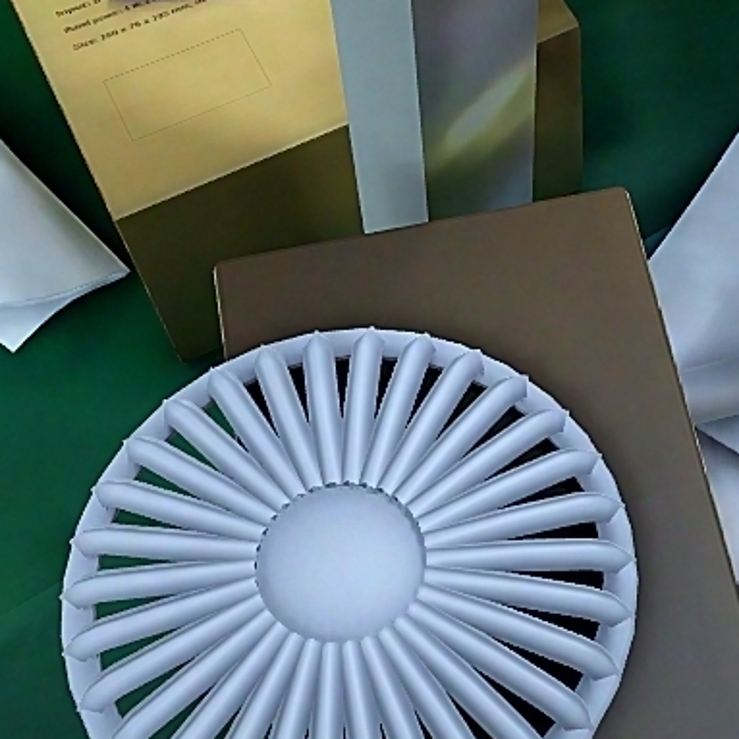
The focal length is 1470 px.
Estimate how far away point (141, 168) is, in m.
0.49
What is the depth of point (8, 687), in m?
0.51
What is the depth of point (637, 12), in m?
0.62
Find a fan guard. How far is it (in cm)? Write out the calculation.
Location: (292, 585)
Endpoints: (85, 724), (613, 480)
Apparent size = sqrt((613 - 85)^2 + (724 - 480)^2) = 582 px
True size ≈ 11.6 cm
Distance = focal length * true size / apparent size = 1470 * 11.6 / 582 = 29.3 cm
